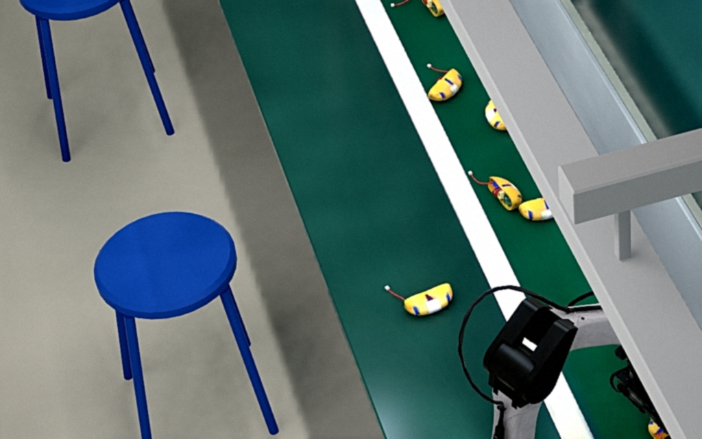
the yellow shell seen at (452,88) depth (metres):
3.7
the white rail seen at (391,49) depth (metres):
3.9
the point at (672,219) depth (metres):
2.1
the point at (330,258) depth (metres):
3.4
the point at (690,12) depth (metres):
3.9
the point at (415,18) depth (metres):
3.9
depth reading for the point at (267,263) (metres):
4.5
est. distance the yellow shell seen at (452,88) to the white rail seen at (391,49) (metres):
0.2
